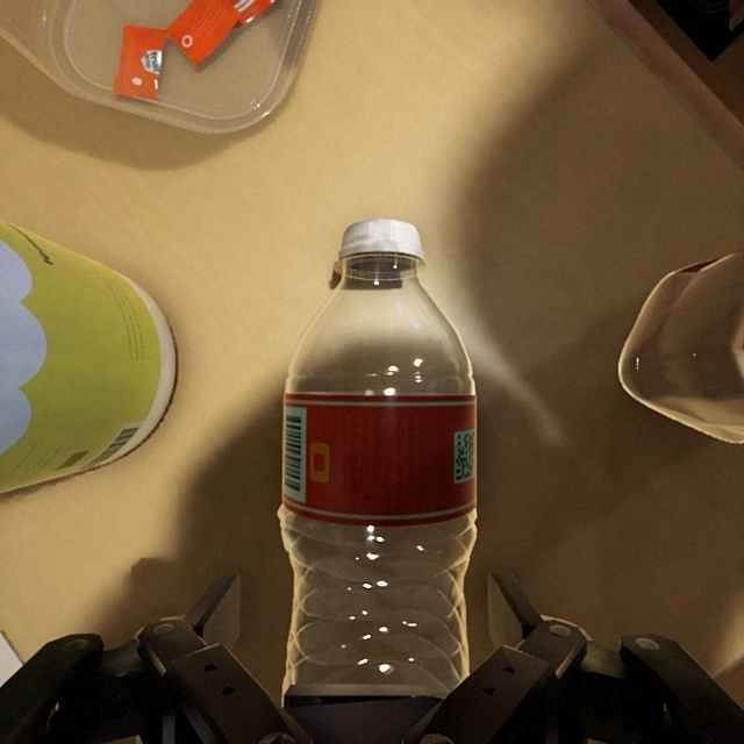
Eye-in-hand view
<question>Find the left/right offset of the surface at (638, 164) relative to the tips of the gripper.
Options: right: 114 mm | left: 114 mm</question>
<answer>right: 114 mm</answer>
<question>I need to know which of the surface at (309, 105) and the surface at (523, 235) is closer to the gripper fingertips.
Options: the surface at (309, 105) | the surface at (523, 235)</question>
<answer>the surface at (523, 235)</answer>
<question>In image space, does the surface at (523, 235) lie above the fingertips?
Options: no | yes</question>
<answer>yes</answer>
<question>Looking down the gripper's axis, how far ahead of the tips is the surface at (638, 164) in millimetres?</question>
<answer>15 mm</answer>
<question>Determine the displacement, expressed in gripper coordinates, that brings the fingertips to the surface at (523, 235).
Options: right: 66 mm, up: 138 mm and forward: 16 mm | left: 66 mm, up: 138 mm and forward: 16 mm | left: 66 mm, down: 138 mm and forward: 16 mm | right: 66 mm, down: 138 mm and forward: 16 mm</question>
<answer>right: 66 mm, up: 138 mm and forward: 16 mm</answer>
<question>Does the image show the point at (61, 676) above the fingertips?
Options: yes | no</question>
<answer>no</answer>
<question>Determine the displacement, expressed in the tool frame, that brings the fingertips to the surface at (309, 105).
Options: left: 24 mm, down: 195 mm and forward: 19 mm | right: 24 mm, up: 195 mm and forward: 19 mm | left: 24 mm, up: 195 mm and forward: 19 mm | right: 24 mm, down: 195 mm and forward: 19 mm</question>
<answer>left: 24 mm, up: 195 mm and forward: 19 mm</answer>
